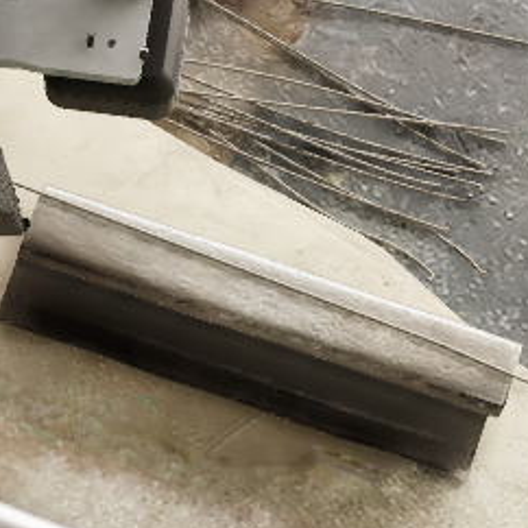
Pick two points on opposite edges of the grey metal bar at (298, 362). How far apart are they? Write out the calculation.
True span: about 23.6 cm
Opposite edges: (17, 257), (482, 431)
Span in the image = sqrt((482 - 17)^2 + (431 - 257)^2) = 496 px
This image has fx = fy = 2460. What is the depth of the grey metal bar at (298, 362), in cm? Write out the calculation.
Distance = focal length * true span / span in the image = 2460 * 23.6 / 496 = 117.0 cm
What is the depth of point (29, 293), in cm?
117.7
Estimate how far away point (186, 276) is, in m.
1.14
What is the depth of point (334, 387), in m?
1.17
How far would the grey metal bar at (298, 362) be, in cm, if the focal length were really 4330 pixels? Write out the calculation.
Distance = focal length * true span / span in the image = 4330 * 23.6 / 496 = 206.0 cm
